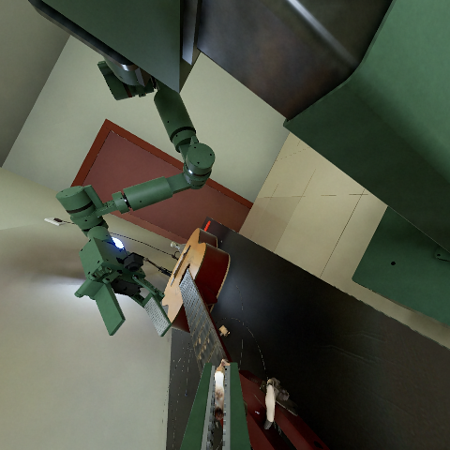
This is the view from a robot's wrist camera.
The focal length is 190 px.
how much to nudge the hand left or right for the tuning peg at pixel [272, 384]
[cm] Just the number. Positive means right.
4
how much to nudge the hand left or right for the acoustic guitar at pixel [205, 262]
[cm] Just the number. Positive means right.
-6
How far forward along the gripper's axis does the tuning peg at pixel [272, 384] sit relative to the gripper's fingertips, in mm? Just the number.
35
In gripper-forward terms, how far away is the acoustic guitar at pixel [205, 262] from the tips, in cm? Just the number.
41
